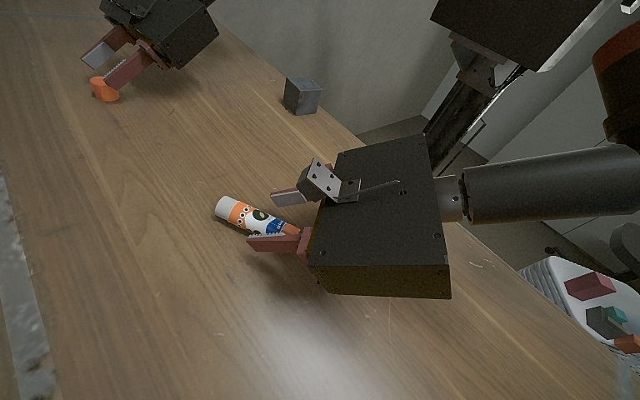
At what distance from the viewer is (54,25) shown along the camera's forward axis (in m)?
0.441

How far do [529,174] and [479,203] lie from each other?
3.2cm

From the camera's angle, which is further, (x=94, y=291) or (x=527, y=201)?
(x=94, y=291)

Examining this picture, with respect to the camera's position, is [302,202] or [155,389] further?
[302,202]

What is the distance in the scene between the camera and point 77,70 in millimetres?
375

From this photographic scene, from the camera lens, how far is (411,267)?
13.1cm

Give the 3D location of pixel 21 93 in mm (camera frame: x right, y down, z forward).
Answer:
(-409, -146, 314)

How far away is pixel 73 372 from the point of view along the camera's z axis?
16.4 cm

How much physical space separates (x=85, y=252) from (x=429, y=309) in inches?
14.13

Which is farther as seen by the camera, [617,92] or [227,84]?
[227,84]

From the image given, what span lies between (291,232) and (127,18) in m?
0.369

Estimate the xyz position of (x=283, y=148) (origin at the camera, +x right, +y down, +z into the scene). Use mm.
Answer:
(-61, -86, 383)

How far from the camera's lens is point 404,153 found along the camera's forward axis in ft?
0.671

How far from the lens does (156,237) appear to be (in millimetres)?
239

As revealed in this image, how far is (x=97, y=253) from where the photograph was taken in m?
0.216

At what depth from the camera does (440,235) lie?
0.446 feet

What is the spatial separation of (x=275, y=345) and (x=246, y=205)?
5.65 inches
